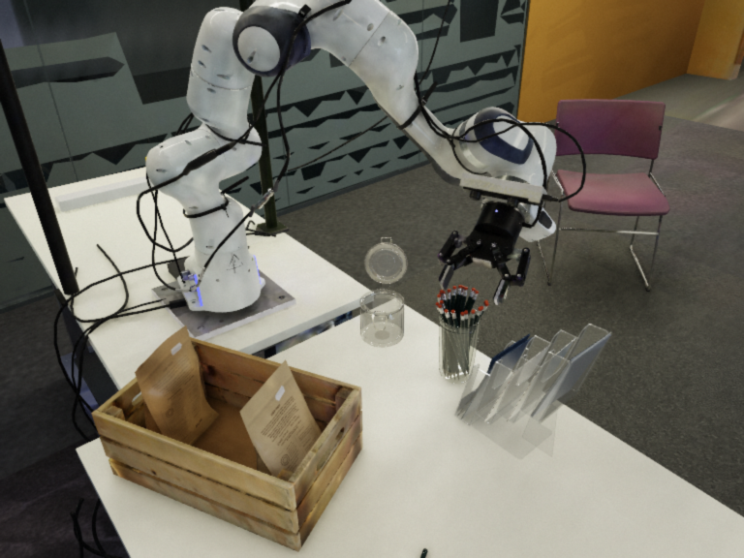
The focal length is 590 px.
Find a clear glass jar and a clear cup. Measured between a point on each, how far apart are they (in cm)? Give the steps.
Clear glass jar: at (380, 323), depth ≈ 122.7 cm
Clear cup: at (457, 364), depth ≈ 112.8 cm
Offset across the image ≈ 16.4 cm
Depth offset = 122.7 - 112.8 = 9.9 cm
Distance = sqrt(offset across the image^2 + depth offset^2) = sqrt(16.4^2 + 9.9^2) = 19.2 cm
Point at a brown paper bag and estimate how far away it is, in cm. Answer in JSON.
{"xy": [168, 386], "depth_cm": 95.1}
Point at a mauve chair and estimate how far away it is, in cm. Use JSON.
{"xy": [608, 197], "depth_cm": 262.4}
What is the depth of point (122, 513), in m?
0.914
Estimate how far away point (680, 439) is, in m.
2.000
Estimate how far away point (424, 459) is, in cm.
99.9
